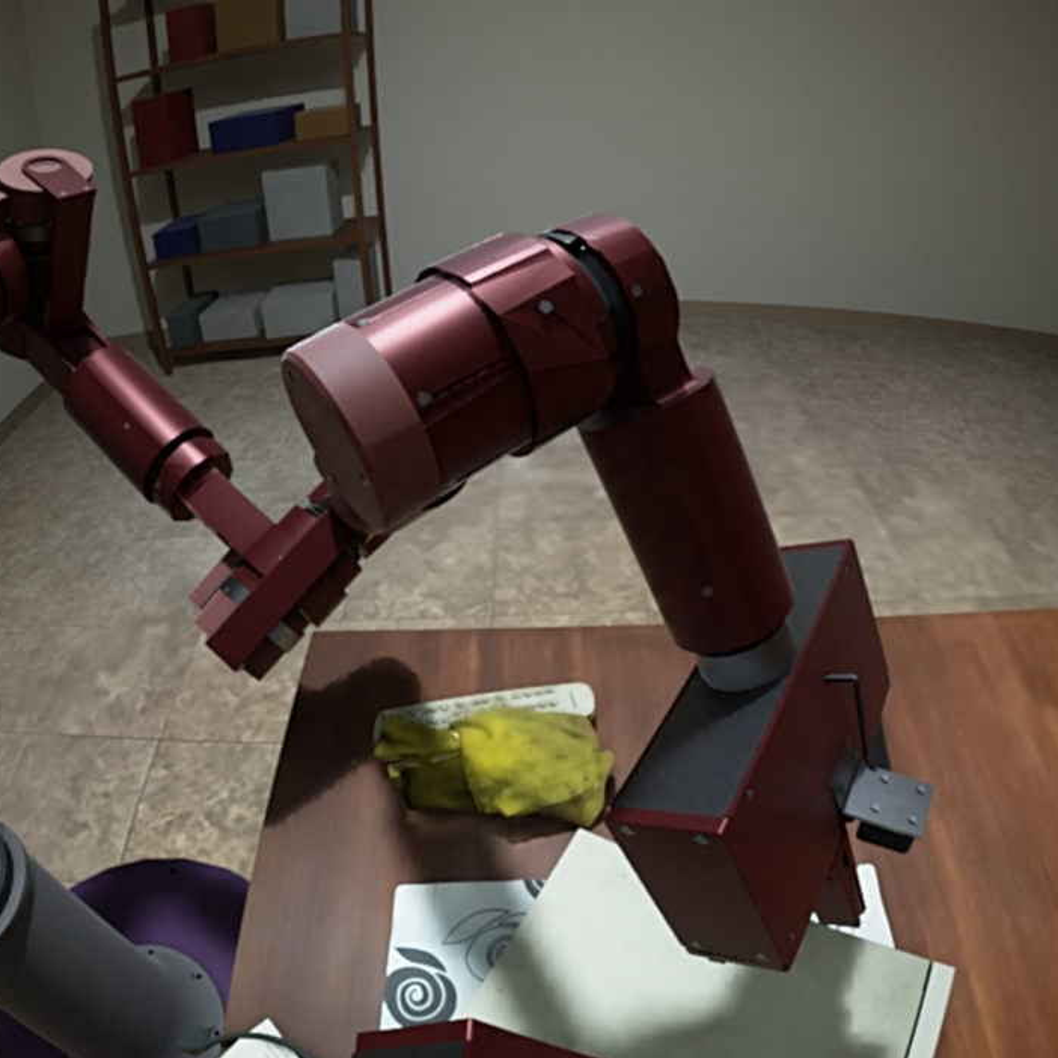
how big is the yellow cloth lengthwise 0.173 m
